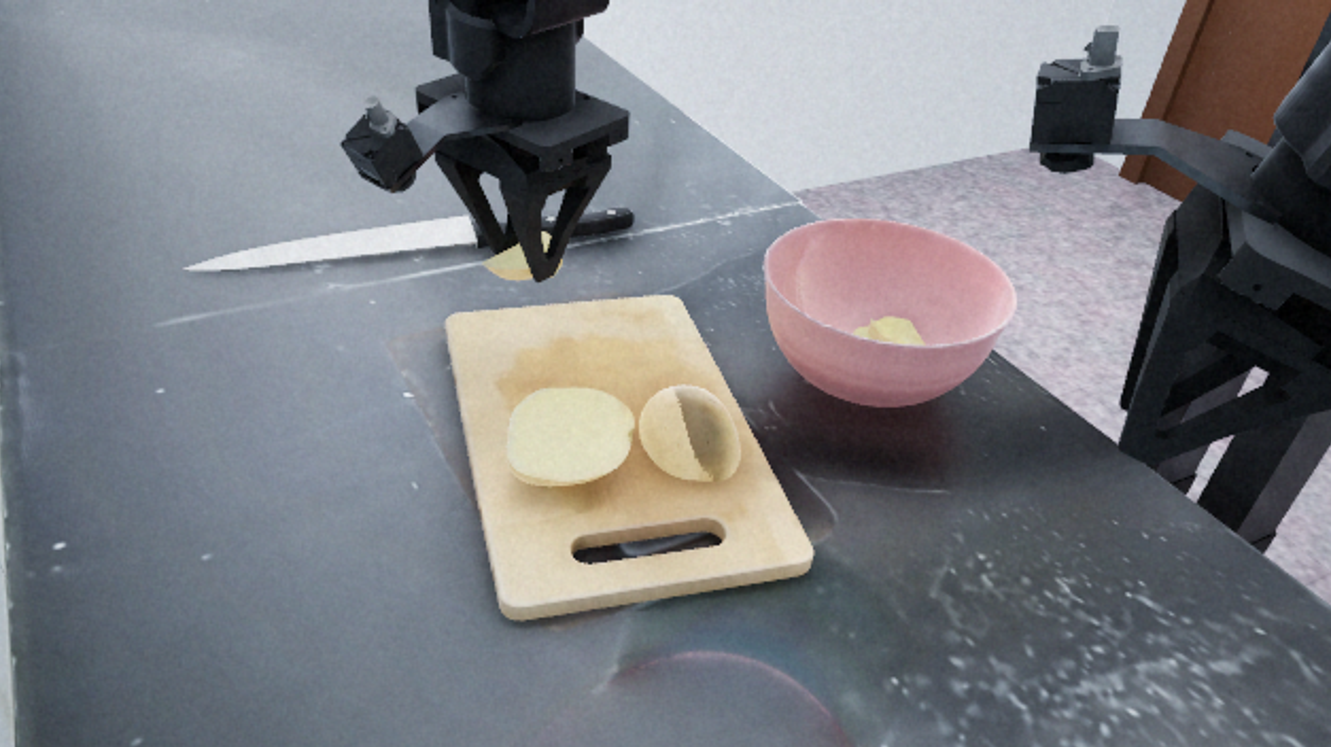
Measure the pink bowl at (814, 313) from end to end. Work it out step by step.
Physical size: about 14.3 cm
Edge pixels: (768, 313), (1014, 313)
Size in the image = 1014 - 768 = 246 px
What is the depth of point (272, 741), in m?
0.415
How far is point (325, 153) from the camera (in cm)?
84.8
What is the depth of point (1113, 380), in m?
2.210
